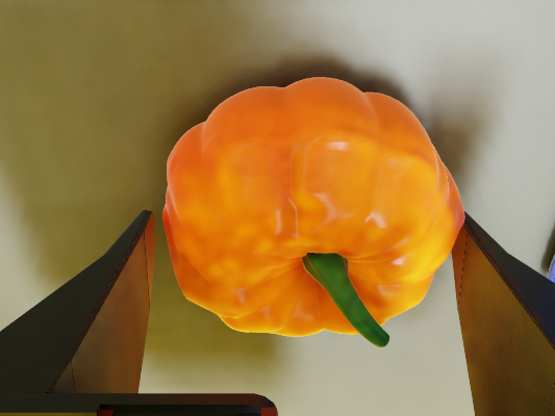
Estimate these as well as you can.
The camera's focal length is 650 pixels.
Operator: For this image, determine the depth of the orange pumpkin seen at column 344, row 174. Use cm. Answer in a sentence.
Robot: The orange pumpkin seen at column 344, row 174 has a depth from the camera of 14.7 centimeters.
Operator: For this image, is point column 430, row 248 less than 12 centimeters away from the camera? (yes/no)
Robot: No
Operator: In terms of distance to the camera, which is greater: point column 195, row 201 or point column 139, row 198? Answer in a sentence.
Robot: For point column 195, row 201 versus point column 139, row 198, the deeper object is point column 139, row 198.
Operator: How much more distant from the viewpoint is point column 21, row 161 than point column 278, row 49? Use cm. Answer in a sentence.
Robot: Point column 21, row 161 is more remote from the camera than point column 278, row 49 by 2.8 centimeters.
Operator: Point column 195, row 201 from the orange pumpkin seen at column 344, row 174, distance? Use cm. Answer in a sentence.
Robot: The 3D distance between point column 195, row 201 and the orange pumpkin seen at column 344, row 174 comes to 3.7 centimeters.
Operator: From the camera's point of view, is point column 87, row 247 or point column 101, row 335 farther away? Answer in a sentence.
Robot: When point column 101, row 335 and point column 87, row 247 are compared by camera distance, the farther is point column 87, row 247.
